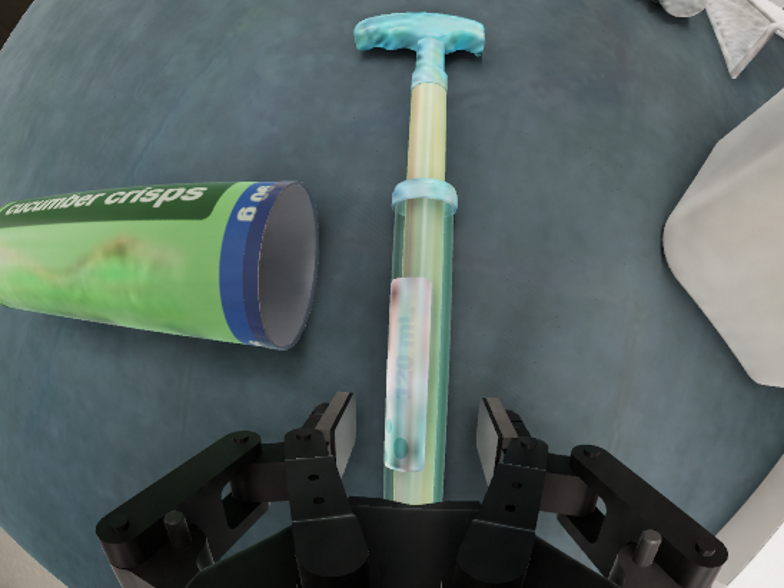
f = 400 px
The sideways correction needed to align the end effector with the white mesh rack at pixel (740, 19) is 25 cm right.
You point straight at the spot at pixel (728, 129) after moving 22 cm right and 16 cm up.
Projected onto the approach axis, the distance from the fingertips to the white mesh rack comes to 7 cm.
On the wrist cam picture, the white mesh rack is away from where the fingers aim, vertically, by 27 cm up.
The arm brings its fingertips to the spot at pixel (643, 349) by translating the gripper 12 cm right, 2 cm up and 4 cm forward.
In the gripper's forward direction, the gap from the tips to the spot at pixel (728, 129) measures 8 cm.
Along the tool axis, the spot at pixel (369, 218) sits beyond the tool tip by 5 cm.
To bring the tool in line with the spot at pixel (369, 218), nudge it left.
